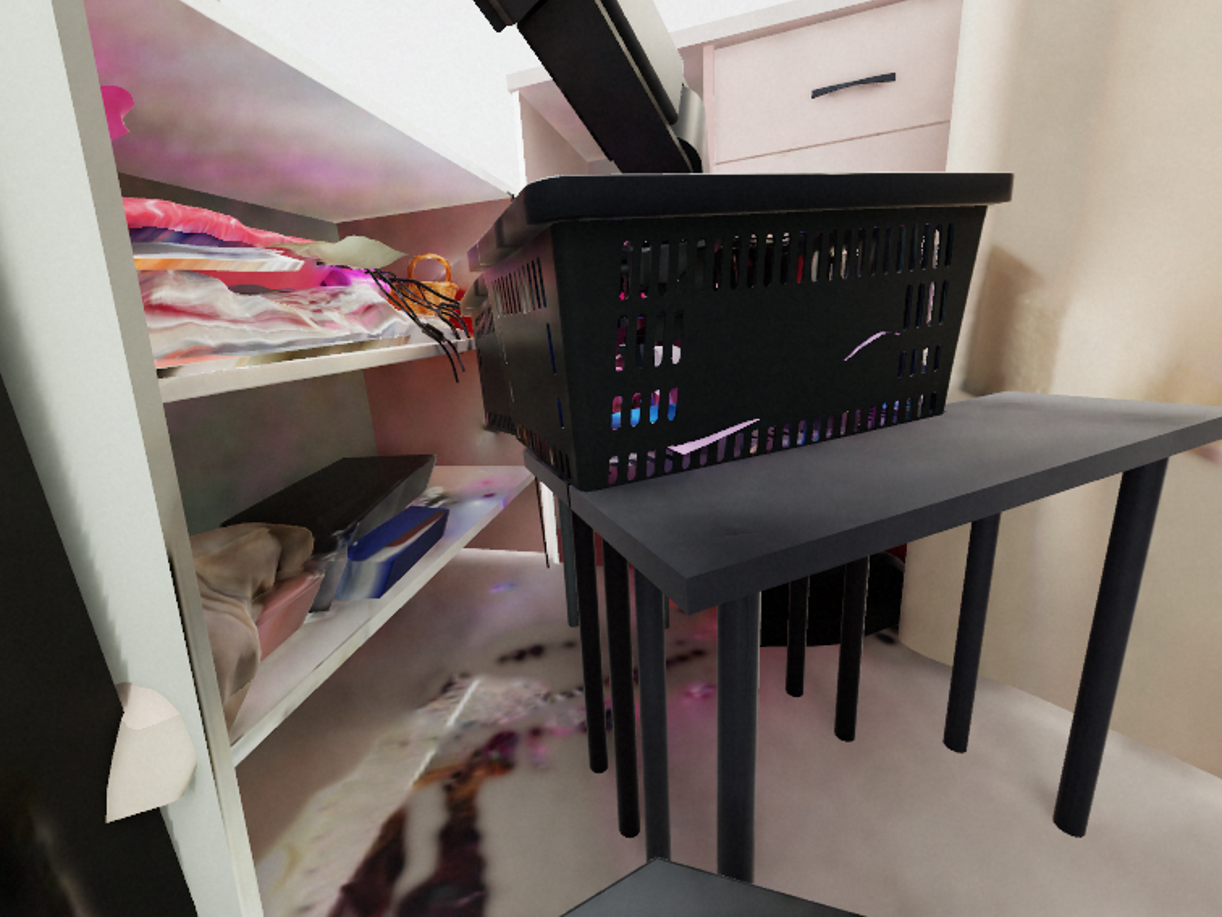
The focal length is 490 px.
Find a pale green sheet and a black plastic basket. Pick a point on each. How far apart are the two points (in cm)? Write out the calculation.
Pale green sheet: pixel (370, 254), depth ≈ 56.0 cm
Black plastic basket: pixel (729, 382), depth ≈ 38.4 cm
Gap across the image ≈ 39.3 cm
Depth gap = 56.0 − 38.4 = 17.6 cm
Total distance = √(gap across the image² + depth gap²) = √(39.3² + 17.6²) = 43.1 cm
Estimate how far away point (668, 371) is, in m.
0.36
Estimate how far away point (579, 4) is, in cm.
26.9
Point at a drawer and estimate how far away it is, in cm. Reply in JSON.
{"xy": [857, 78], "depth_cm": 76.1}
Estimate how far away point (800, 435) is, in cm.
45.2
